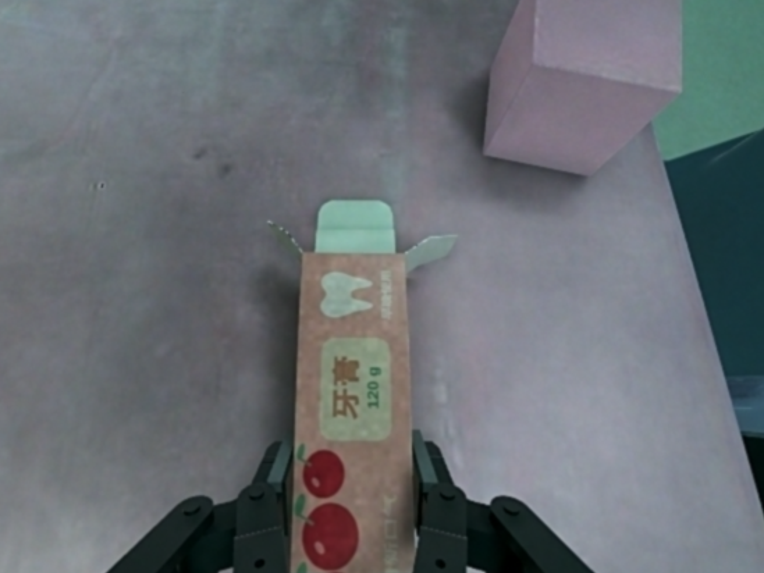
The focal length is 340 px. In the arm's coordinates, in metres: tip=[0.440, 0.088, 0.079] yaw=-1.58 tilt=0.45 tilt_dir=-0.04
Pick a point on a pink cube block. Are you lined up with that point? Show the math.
Pink cube block: at (561, 60)
Going straight down, the gripper lands at: (353, 449)
Error right in the image ≈ 0.095 m
Error up in the image ≈ 0.174 m
Image right, in the arm's axes = (cos(yaw), sin(yaw)) = (cos(-1.58), sin(-1.58)) = (-0.009, -1.000)
Image up, in the arm's axes = (-sin(yaw), cos(yaw)) = (1.000, -0.009)
Move = error right × image right + error up × image up = 0.095 × (-0.009, -1.000) + 0.174 × (1.000, -0.009) = (0.173, -0.097) m
Goal = tip + move = (0.440, 0.088) + (0.173, -0.097) = (0.613, -0.009) m
Distance to move = √(0.173² + (-0.097)²) = 0.198 m
Lined up (within 0.02 m)? 0.198 ≥ 0.02, so no
